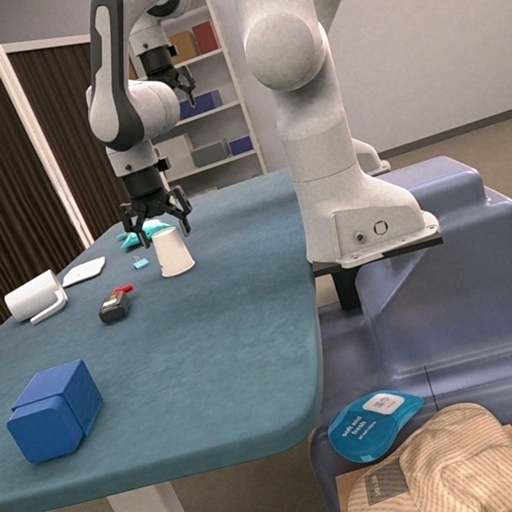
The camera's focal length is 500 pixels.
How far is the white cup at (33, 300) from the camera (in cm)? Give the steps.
Physical size: about 12.7 cm
Edges: (12, 314), (60, 285)
Apparent size = sqrt((60 - 12)^2 + (314 - 285)^2) = 56 px
Distance from the camera = focal length * physical size / apparent size = 500 * 12.7 / 56 = 113.4 cm
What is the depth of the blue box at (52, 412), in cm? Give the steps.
Physical size: about 11.4 cm
Edges: (11, 434), (98, 389)
Apparent size = sqrt((98 - 11)^2 + (434 - 389)^2) = 98 px
Distance from the camera = focal length * physical size / apparent size = 500 * 11.4 / 98 = 58.2 cm
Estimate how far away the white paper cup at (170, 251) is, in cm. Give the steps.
Physical size: about 6.1 cm
Edges: (157, 256), (185, 247)
Apparent size = sqrt((185 - 157)^2 + (256 - 247)^2) = 29 px
Distance from the camera = focal length * physical size / apparent size = 500 * 6.1 / 29 = 105.2 cm
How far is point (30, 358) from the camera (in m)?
0.881
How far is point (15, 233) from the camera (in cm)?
180.5
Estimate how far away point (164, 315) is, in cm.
86.0
